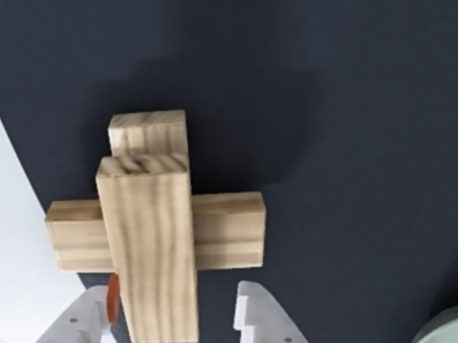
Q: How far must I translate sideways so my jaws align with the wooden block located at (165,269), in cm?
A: 0.3 cm left, more or less.
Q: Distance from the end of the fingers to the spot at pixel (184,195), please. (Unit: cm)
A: It's 2.3 cm.
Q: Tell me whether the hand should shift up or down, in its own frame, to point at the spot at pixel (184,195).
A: Move up.
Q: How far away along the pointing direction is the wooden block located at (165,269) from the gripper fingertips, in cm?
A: 1.2 cm or so.
